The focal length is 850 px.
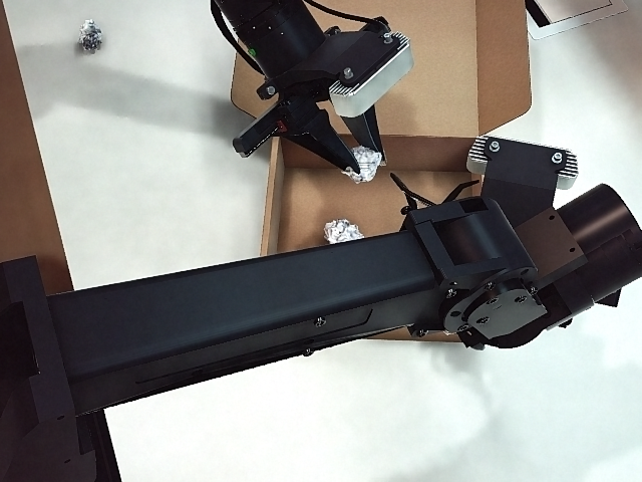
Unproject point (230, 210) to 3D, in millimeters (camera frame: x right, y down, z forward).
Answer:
(-91, -31, 850)

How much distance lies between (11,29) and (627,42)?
0.702m

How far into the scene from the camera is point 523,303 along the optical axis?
1.525ft

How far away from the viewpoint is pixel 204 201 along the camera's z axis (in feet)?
2.810

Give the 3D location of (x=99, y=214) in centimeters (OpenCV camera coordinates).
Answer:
(-22.3, -2.7, 85.4)

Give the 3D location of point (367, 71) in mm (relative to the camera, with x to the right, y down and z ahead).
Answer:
(33, -119, 596)

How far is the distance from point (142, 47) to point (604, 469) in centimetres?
65.4

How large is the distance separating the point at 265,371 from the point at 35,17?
52.9 cm

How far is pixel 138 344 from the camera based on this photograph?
37.6 centimetres

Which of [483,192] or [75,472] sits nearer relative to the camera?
[75,472]

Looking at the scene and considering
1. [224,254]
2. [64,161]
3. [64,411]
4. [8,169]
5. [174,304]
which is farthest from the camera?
[8,169]

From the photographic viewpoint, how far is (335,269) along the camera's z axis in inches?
16.47

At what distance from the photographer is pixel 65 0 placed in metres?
1.008

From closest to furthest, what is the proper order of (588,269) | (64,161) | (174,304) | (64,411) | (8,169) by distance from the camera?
(64,411)
(174,304)
(588,269)
(64,161)
(8,169)

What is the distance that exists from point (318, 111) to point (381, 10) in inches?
10.14

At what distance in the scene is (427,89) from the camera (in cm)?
82.9

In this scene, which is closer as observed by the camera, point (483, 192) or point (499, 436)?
point (483, 192)

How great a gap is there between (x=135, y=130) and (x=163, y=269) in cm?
17.6

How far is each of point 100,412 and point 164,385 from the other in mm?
1070

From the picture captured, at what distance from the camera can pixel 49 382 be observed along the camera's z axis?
354 mm

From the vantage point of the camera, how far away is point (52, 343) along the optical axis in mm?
364

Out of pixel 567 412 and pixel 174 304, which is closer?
pixel 174 304

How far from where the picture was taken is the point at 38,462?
0.373m
